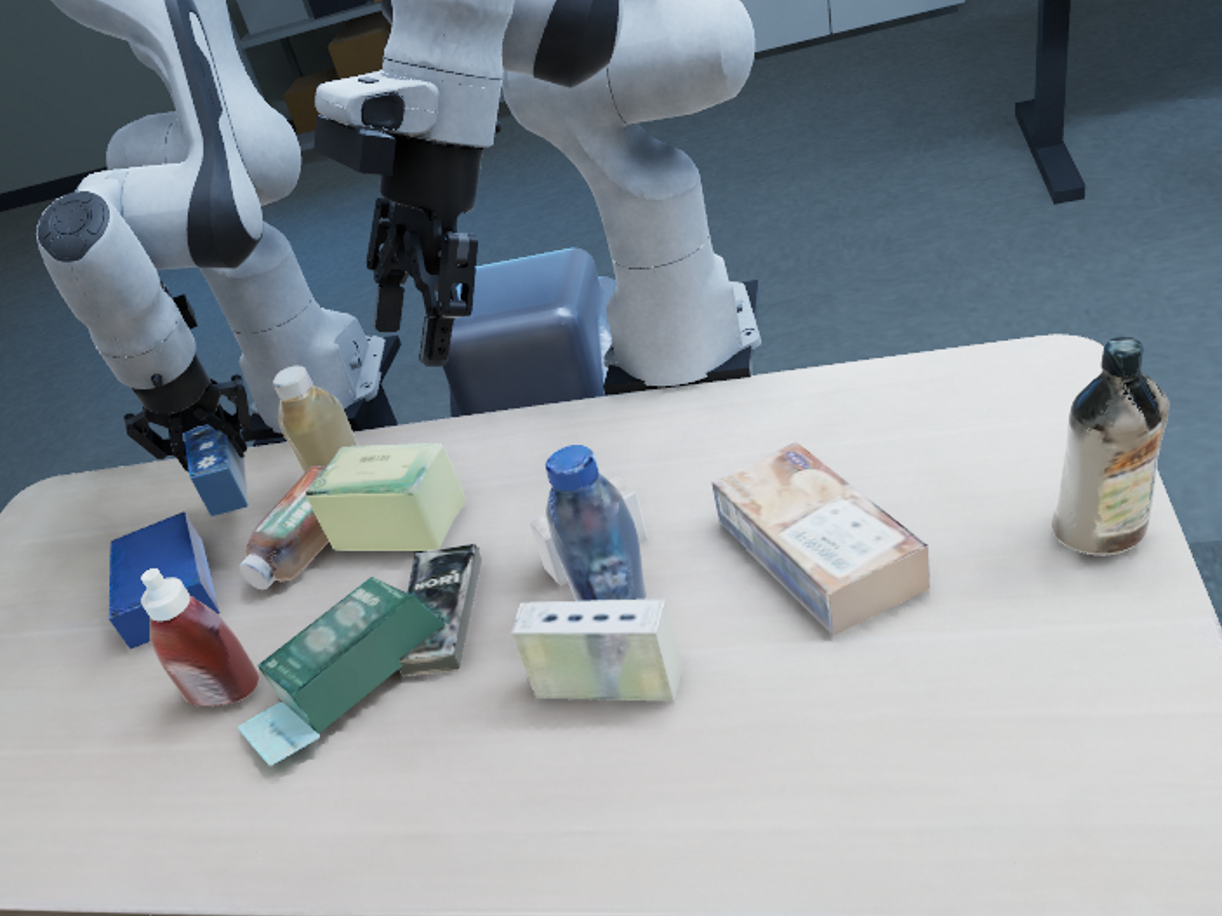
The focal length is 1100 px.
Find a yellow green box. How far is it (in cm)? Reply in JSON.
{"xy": [409, 501], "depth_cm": 112.4}
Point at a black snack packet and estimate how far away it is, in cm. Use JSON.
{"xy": [459, 574], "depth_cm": 109.0}
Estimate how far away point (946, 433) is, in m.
1.079
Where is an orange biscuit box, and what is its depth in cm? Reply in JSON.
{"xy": [798, 513], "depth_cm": 97.8}
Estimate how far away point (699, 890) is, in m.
0.788
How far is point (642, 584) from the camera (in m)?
1.002
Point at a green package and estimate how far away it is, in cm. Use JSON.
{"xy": [322, 683], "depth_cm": 99.1}
